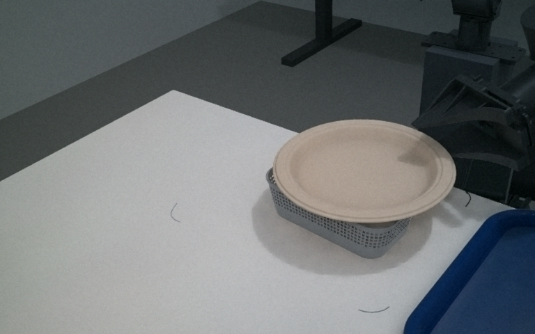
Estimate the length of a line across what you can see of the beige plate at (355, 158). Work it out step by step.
Physical size ≈ 22.3 cm
Opposite edges: (273, 171), (456, 171)
Apparent size = 456 - 273 = 183 px
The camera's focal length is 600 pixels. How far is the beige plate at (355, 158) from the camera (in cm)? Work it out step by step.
Depth = focal length * physical size / apparent size = 600 * 22.3 / 183 = 73.1 cm
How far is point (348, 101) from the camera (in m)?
2.631
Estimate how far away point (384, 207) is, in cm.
70.8
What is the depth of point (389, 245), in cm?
71.7
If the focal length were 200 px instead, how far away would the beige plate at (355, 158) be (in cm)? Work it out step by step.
Depth = focal length * physical size / apparent size = 200 * 22.3 / 183 = 24.4 cm
